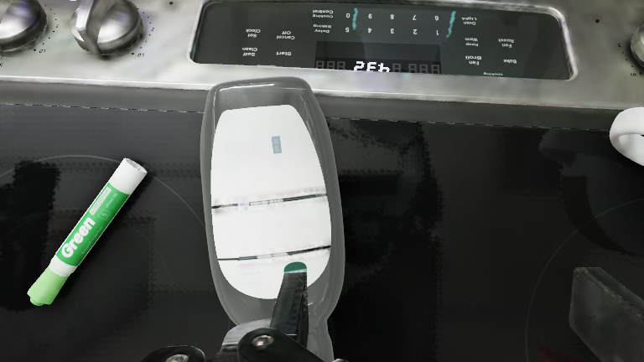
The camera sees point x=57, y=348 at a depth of 34.5cm.
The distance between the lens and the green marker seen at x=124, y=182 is 32.7cm.
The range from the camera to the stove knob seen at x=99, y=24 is 34.0cm.
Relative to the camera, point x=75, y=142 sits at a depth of 34.6cm.
